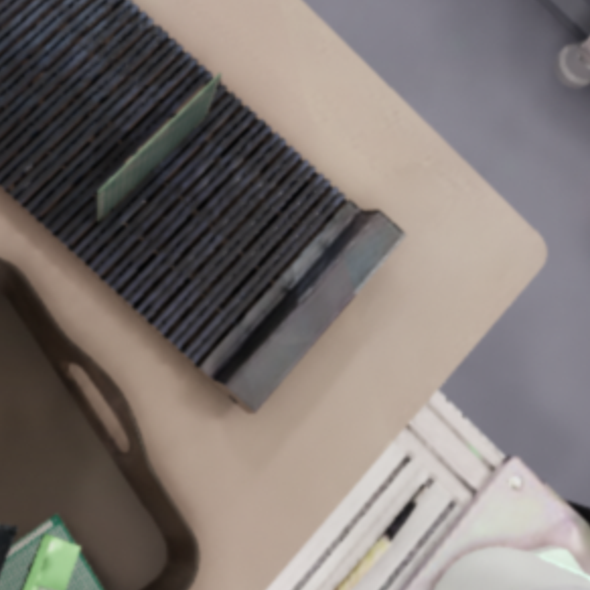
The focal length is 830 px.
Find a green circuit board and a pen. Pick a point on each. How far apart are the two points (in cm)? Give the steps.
Green circuit board: pixel (173, 136), depth ≈ 60.5 cm
Pen: pixel (380, 552), depth ≈ 75.3 cm
Offset across the image ≈ 39.7 cm
Depth offset = 75.3 - 60.5 = 14.8 cm
Distance = sqrt(offset across the image^2 + depth offset^2) = sqrt(39.7^2 + 14.8^2) = 42.4 cm
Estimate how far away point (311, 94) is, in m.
0.696
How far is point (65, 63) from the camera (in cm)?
63.8
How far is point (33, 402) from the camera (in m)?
0.603
